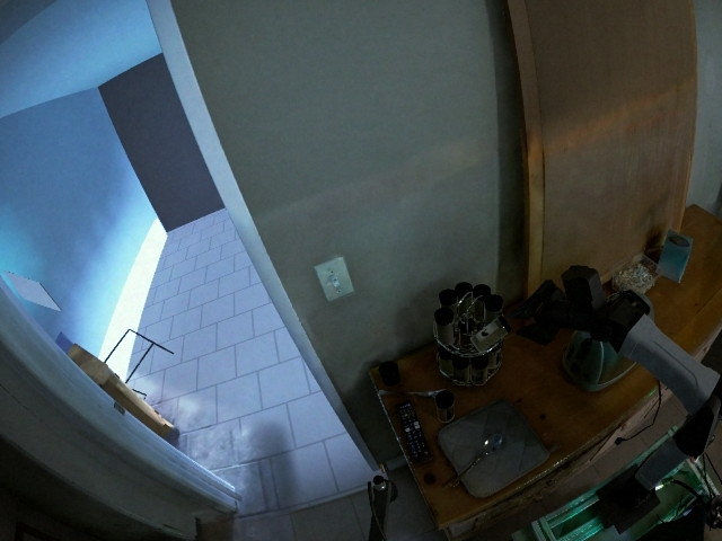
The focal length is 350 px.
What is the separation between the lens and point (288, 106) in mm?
550

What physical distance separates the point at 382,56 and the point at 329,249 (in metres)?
0.406

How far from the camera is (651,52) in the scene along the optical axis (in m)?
0.586

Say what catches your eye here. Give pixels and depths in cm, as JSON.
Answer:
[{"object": "blue tissue box", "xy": [677, 251], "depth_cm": 83.3}, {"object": "gray quilted mat", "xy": [502, 472], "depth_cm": 64.1}, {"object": "remote control", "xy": [416, 449], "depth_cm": 73.2}]

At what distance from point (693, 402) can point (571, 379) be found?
18.31 inches

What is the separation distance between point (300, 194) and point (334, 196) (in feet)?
0.223

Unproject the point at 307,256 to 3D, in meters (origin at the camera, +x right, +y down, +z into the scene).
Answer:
(-0.114, -0.030, 0.734)

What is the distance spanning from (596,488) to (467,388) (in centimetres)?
45.5

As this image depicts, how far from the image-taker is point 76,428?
81.5 cm

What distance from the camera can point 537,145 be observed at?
2.134 feet

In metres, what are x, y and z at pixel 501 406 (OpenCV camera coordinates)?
(0.350, 0.339, 0.773)

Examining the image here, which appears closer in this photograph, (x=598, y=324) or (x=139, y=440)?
(x=598, y=324)

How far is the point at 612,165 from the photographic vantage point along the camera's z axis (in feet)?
2.411

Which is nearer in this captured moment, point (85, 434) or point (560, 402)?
point (560, 402)

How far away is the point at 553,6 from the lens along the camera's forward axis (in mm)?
490

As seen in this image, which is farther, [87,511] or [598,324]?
[87,511]

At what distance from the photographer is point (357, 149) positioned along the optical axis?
63.2 centimetres

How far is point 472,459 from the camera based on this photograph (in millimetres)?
688
